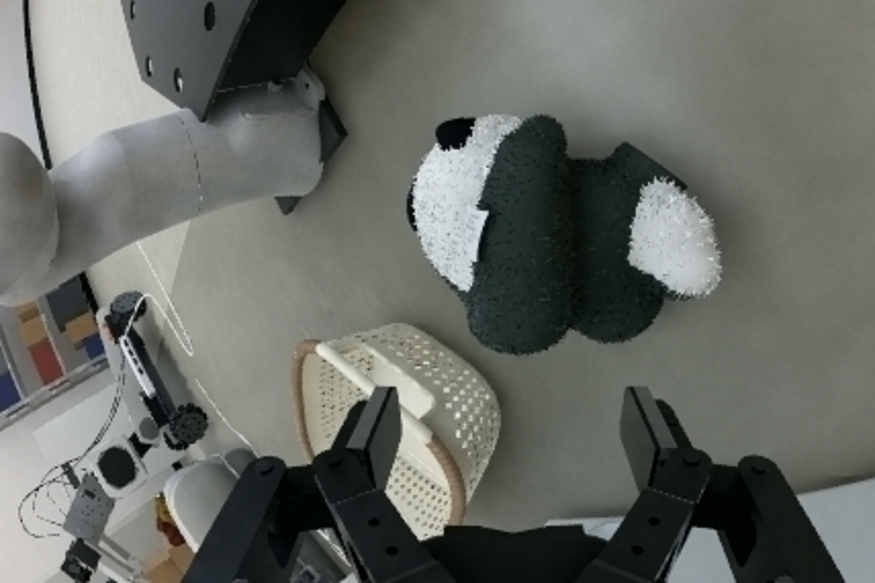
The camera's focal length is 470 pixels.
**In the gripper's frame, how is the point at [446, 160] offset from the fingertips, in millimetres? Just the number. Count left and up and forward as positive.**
35, 75, 123

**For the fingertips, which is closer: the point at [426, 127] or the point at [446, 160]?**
point at [446, 160]

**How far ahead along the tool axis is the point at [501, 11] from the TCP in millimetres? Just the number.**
220

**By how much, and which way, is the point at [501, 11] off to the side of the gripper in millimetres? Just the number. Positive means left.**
5

